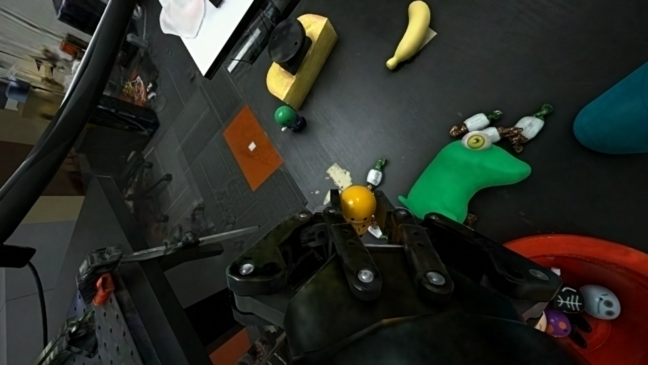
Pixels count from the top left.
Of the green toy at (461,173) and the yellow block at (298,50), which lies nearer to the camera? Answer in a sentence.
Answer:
The nearer to the camera, of the green toy at (461,173) and the yellow block at (298,50), is the green toy.
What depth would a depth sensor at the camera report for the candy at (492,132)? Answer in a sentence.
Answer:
The camera sees the candy at (492,132) at a depth of 23.3cm.
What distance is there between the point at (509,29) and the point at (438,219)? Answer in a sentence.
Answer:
Between the point at (509,29) and the point at (438,219), the distance is 30.0cm.
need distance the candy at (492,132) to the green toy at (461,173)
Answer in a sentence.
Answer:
In the real scene, the candy at (492,132) and the green toy at (461,173) are separated by 7.6cm, point to point.
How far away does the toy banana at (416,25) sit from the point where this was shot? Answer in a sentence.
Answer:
The distance between the camera and the toy banana at (416,25) comes out to 26.7cm.
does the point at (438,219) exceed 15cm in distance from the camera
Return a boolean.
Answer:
False
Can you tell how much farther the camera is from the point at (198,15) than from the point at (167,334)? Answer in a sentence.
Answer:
Relative to the point at (167,334), the point at (198,15) is further back by 48.2cm.
